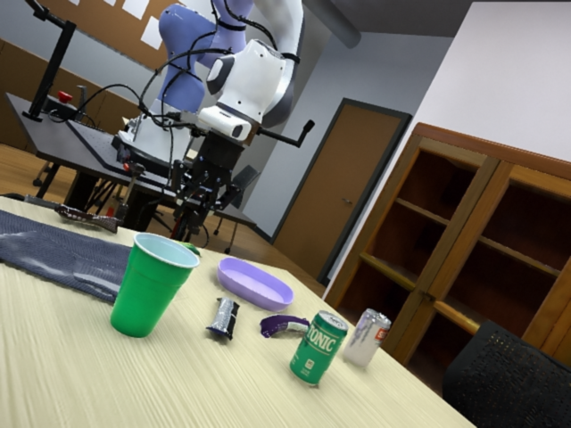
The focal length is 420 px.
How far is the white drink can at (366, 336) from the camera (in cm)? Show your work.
Physical size ≈ 11.5 cm
Edge pixels: (352, 364), (380, 313)
Size in pixels = √((380 - 352)² + (364 - 313)²) = 58 px
Distance from the camera = focal length · physical size / size in pixels = 420 · 11.5 / 58 = 83.3 cm
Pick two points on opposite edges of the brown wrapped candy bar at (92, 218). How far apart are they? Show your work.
Physical size ≈ 12.1 cm
Edge pixels: (54, 208), (117, 226)
Size in pixels = √((117 - 54)² + (226 - 208)²) = 66 px
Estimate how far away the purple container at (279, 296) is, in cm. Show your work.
Physical size ≈ 17.9 cm
Edge pixels: (217, 266), (289, 304)
Size in pixels = √((289 - 217)² + (304 - 266)²) = 81 px
Distance from the camera = focal length · physical size / size in pixels = 420 · 17.9 / 81 = 92.8 cm
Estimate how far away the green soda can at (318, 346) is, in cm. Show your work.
Physical size ≈ 11.6 cm
Edge pixels: (300, 381), (335, 315)
Size in pixels = √((335 - 300)² + (381 - 315)²) = 75 px
Distance from the camera = focal length · physical size / size in pixels = 420 · 11.6 / 75 = 65.0 cm
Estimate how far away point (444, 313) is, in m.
1.619
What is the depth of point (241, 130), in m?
0.733
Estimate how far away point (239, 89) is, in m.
0.737
